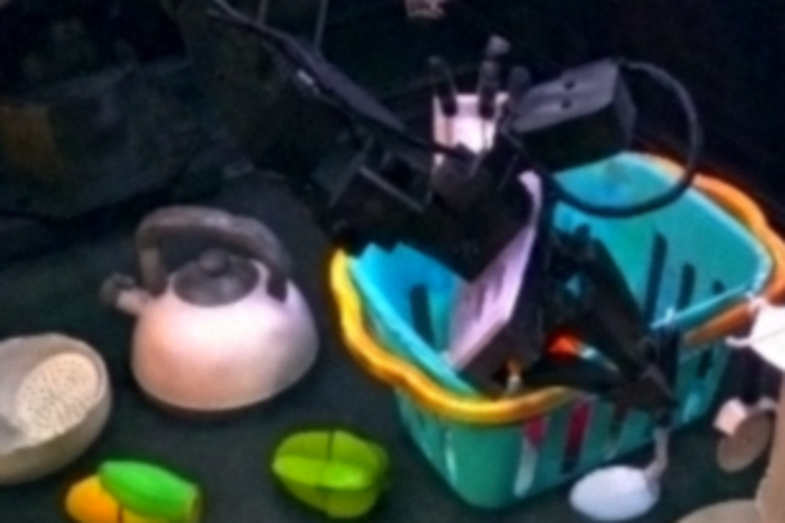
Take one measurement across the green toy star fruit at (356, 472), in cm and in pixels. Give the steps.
Physical size: about 4.9 cm
Edge pixels: (340, 517), (368, 441)
Size in pixels = sqrt((368 - 340)^2 + (517 - 441)^2) = 81 px
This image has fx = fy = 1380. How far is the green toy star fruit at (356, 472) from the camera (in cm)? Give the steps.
Depth = focal length * physical size / size in pixels = 1380 * 4.9 / 81 = 83.5 cm
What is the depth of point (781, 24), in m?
1.049
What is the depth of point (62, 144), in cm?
106.6
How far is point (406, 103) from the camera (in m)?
1.276
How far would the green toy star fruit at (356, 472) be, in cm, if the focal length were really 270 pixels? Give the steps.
Depth = focal length * physical size / size in pixels = 270 * 4.9 / 81 = 16.3 cm
